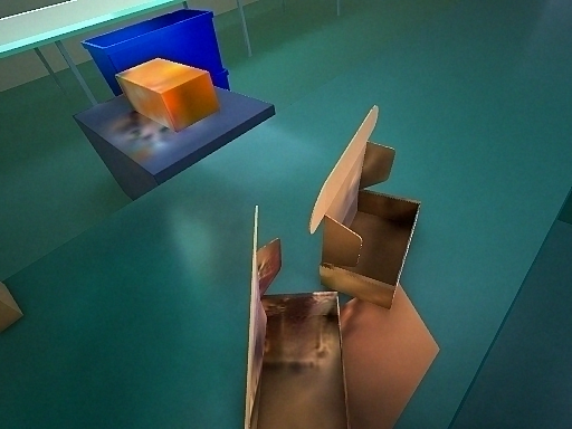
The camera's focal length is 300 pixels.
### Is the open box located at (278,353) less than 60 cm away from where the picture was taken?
yep

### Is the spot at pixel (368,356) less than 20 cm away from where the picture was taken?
nope

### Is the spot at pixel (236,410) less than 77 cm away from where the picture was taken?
yep

